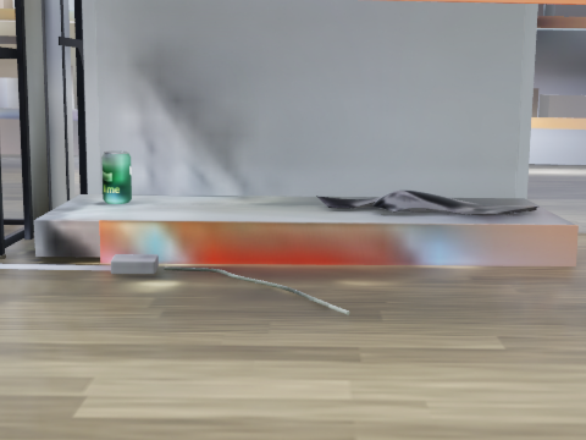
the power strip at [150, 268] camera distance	5 ft
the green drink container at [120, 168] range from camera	6 ft
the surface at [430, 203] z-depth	6 ft
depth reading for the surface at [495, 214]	6 ft
